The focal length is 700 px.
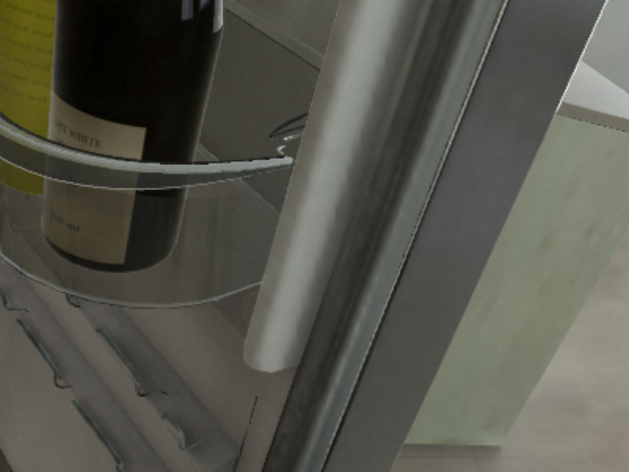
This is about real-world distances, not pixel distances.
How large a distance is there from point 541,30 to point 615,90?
864 mm

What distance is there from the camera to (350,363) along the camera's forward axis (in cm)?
40.5

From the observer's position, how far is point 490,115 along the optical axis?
0.352 meters

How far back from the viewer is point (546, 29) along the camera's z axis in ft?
1.124

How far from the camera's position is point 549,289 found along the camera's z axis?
1109 mm

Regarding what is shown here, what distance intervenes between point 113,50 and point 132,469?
37.0cm

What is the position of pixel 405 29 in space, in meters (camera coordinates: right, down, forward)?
(0.043, -0.096, 0.326)

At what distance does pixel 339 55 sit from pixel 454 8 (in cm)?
5.5

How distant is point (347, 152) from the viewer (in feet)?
1.144

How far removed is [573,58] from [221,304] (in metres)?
0.275

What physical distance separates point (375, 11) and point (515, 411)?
1.099 meters

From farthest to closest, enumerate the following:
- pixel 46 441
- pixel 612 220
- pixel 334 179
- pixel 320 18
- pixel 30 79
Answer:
pixel 612 220 > pixel 46 441 > pixel 320 18 > pixel 30 79 > pixel 334 179

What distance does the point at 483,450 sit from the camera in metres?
1.289

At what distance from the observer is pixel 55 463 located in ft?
2.426

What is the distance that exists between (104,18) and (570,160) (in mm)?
807

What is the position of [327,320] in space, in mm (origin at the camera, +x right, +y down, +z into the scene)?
(8, 48, 403)

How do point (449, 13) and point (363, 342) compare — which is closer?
point (449, 13)

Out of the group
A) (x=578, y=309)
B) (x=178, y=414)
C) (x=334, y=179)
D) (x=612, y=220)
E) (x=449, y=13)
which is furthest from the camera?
(x=578, y=309)

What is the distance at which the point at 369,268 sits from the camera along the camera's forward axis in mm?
372

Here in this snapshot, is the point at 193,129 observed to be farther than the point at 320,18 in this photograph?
No

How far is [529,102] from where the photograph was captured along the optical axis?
0.371m

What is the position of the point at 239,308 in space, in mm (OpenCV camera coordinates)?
(-51, 50, 490)

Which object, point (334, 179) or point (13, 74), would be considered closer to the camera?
point (334, 179)
